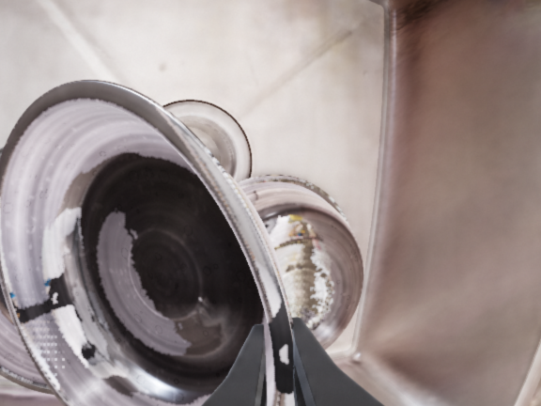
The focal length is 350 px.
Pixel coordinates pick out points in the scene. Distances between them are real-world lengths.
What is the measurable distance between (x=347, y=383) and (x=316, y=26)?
34.5 centimetres

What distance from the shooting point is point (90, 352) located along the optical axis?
203 mm

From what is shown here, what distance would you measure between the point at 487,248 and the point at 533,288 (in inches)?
2.16

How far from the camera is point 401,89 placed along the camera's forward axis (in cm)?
35.4

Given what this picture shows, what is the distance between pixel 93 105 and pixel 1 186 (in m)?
0.092

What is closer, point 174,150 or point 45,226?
point 174,150

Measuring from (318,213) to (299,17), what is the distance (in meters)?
0.199

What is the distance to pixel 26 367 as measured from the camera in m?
0.216

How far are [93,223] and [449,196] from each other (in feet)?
0.971

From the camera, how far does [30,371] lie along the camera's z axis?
0.216m

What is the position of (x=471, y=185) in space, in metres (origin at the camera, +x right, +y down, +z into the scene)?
(0.177, -0.018, 0.274)

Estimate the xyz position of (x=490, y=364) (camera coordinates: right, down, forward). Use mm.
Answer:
(190, 132, 234)

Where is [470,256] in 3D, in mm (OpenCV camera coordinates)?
(176, 43, 271)

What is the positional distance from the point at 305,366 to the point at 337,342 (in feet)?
1.153

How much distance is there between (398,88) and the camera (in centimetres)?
35.8

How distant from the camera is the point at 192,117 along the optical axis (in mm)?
303

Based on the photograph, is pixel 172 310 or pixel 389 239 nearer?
pixel 172 310

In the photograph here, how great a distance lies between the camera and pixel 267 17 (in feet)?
1.009

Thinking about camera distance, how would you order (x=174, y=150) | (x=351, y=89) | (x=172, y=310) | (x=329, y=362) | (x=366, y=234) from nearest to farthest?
(x=329, y=362), (x=174, y=150), (x=172, y=310), (x=351, y=89), (x=366, y=234)

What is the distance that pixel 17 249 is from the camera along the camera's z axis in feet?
0.598

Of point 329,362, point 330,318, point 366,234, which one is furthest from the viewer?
point 366,234

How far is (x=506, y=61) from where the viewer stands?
0.762 ft

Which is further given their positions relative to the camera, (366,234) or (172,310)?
(366,234)
